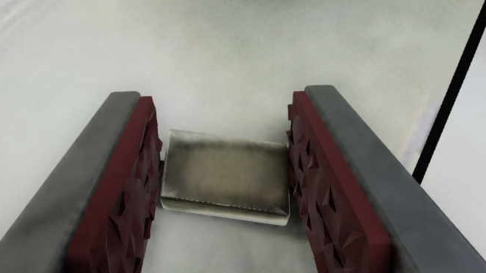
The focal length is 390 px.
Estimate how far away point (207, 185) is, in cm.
7.0
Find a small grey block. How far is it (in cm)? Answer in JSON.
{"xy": [241, 184], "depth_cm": 7.0}
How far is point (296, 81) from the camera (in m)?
0.09
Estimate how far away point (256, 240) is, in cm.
7.1
